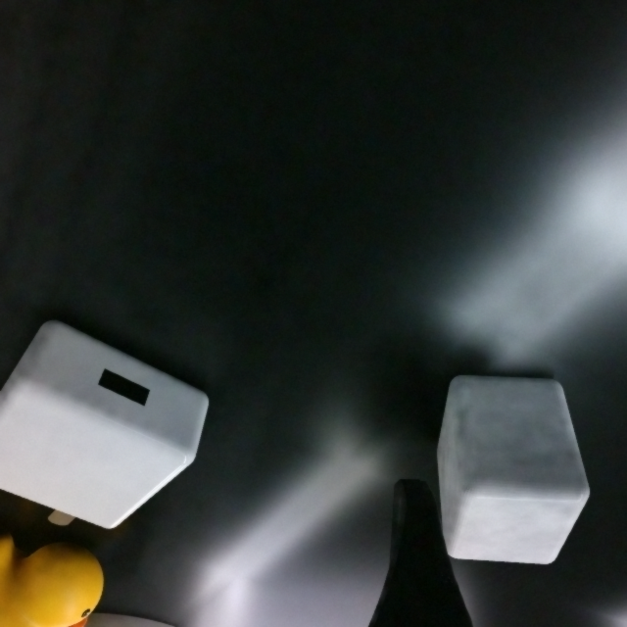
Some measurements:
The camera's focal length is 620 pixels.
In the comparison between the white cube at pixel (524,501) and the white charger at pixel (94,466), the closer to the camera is the white cube.
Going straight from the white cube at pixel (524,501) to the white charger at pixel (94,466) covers 0.104 meters.
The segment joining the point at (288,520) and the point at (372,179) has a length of 0.140 meters.
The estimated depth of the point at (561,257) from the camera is 0.130 meters.
